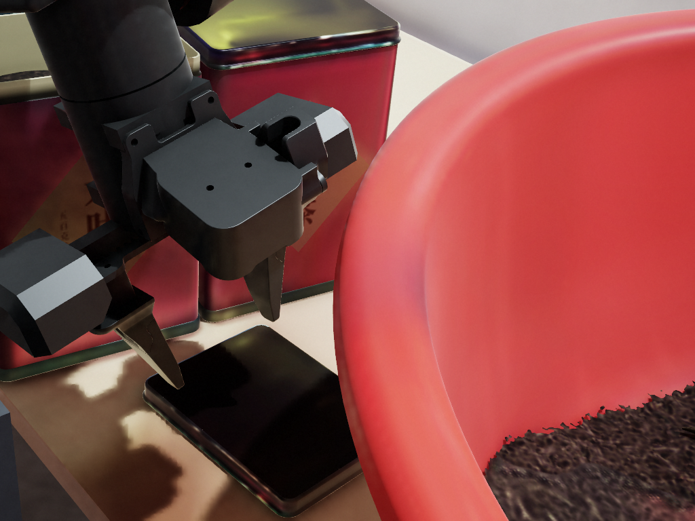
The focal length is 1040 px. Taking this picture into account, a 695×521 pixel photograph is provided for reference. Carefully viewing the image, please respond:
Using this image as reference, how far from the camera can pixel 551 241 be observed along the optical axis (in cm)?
53.6

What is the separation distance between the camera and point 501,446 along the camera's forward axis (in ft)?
1.69

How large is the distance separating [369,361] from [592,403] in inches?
12.93

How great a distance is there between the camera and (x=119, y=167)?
44.2 cm

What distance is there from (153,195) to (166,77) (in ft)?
0.16

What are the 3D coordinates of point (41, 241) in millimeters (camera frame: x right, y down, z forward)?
(-134, -8, 455)

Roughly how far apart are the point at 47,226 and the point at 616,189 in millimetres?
306

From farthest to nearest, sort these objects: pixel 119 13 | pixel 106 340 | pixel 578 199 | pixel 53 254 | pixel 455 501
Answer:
1. pixel 106 340
2. pixel 578 199
3. pixel 53 254
4. pixel 119 13
5. pixel 455 501

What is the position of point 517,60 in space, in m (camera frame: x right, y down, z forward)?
(0.079, -0.093, 0.481)

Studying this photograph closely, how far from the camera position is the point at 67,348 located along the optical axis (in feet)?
1.96

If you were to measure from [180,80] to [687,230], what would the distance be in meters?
0.32

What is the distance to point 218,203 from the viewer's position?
1.352 ft

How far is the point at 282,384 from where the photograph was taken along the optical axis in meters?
0.59

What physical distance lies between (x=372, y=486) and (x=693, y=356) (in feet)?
1.37

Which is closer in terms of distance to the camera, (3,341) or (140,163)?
(140,163)

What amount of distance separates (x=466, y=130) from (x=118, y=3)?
14.8 centimetres

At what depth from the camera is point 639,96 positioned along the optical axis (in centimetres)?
54.6

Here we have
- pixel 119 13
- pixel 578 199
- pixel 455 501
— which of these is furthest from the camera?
pixel 578 199

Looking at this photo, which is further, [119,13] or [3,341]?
[3,341]

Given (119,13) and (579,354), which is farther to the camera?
(579,354)

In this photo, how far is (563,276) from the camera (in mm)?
553

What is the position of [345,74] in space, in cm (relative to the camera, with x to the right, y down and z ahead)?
(-0.1, -10.9, 60.7)

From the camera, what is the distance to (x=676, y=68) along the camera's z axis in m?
0.55
